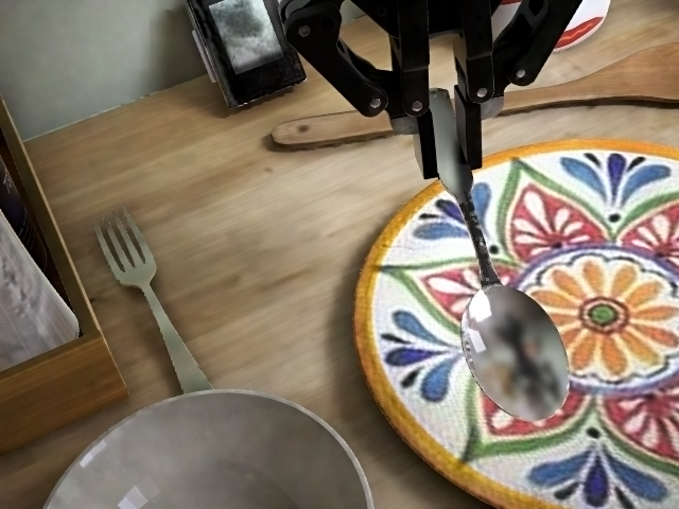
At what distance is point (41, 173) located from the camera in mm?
639

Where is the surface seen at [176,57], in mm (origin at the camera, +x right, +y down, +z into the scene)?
(-122, -148, 688)

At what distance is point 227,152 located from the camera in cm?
63.2

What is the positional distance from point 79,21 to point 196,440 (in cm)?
34.3

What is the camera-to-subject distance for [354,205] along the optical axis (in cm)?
58.1

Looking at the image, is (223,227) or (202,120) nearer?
(223,227)

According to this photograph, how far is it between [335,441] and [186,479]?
81 millimetres

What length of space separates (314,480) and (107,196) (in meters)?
0.28

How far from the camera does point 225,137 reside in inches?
25.34

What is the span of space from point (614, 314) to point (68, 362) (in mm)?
285

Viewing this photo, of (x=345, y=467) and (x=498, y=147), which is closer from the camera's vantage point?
(x=345, y=467)

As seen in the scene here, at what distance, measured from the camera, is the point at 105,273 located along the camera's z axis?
22.18 inches

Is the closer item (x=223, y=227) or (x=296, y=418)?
(x=296, y=418)

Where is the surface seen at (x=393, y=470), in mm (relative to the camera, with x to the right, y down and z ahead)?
(26, 105, 446)

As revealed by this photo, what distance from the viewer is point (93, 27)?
0.64 metres

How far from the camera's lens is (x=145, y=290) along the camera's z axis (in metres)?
0.53

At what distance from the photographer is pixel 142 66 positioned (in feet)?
2.23
